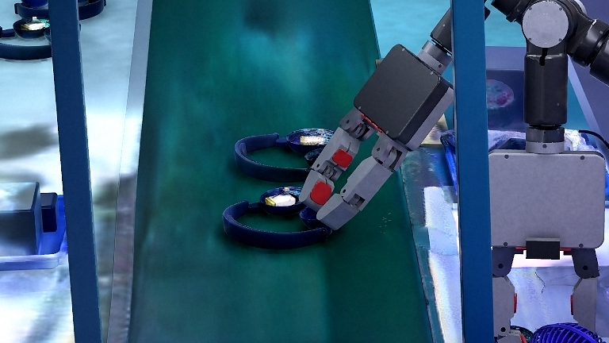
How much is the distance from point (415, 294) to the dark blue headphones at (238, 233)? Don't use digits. one foot
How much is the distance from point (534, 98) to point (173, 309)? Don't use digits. two feet
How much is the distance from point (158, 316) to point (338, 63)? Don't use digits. three feet
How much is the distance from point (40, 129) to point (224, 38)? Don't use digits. two feet
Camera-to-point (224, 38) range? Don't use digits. fourteen feet
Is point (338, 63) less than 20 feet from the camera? yes
